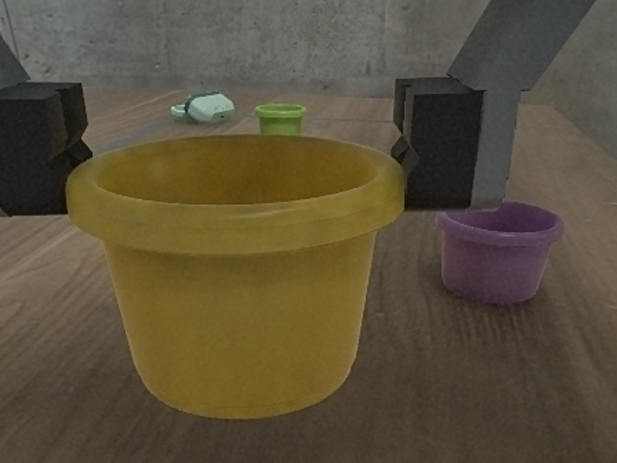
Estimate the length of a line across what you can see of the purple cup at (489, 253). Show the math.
Physical span ≈ 5.0 cm
Edge pixels: (442, 260), (550, 246)
Apparent span = √((550 − 442)² + (260 − 246)²) = 109 px
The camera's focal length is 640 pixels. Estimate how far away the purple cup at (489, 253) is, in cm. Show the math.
Distance = focal length × physical span ÷ apparent span = 640 × 5.0 ÷ 109 = 29.4 cm
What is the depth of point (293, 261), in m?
0.086
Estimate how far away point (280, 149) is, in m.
0.120
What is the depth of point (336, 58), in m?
0.946
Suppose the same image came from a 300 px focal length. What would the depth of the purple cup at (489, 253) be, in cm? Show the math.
Distance = focal length × physical span ÷ apparent span = 300 × 5.0 ÷ 109 = 13.8 cm
